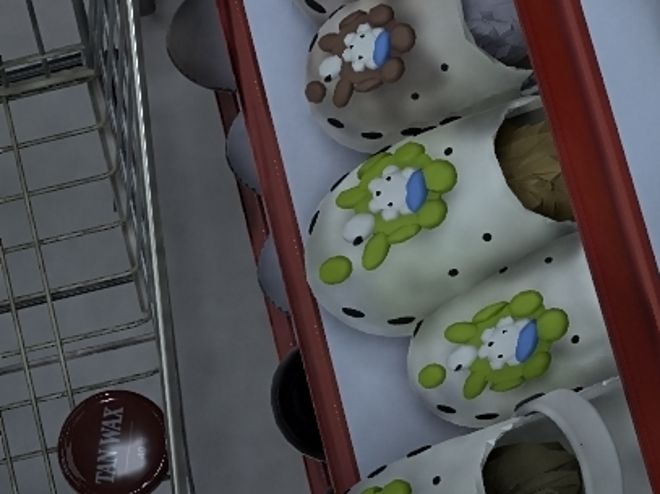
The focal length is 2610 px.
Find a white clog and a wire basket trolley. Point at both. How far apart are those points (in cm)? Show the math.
White clog: pixel (365, 276), depth ≈ 126.4 cm
Wire basket trolley: pixel (127, 2), depth ≈ 126.9 cm
Gap across the image ≈ 17.7 cm
Depth gap = 126.9 − 126.4 = 0.5 cm
Straight-line distance = √(gap across the image² + depth gap²) = √(17.7² + 0.5²) = 17.7 cm
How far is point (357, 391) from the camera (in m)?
1.292
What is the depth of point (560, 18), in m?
1.000
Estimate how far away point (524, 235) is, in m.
1.254
